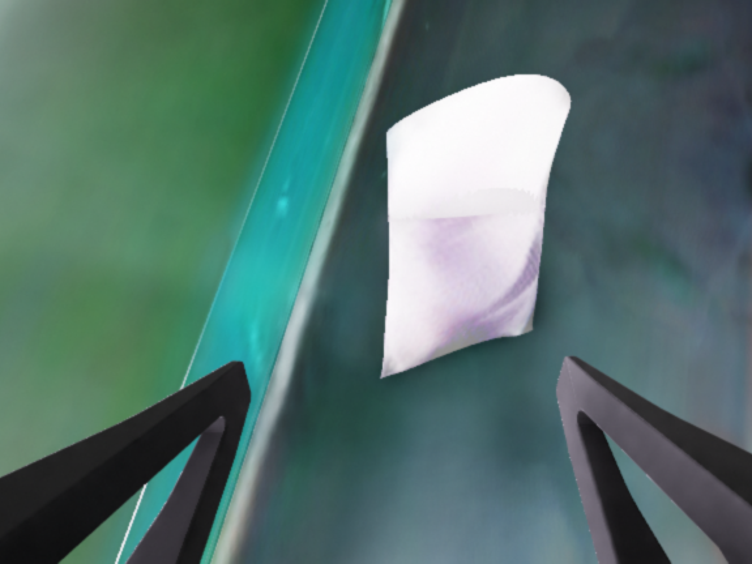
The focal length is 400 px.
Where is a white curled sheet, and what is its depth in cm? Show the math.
Pixel: (454, 213)
Endpoints: (472, 344), (479, 83)
Size in pixels = √((479 - 472)² + (344 - 83)²) = 261 px
Real size ≈ 13.4 cm
Distance from the camera = focal length · real size / size in pixels = 400 · 13.4 / 261 = 20.5 cm
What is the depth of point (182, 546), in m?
0.085
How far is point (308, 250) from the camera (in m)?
0.252
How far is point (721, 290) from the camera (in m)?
0.259
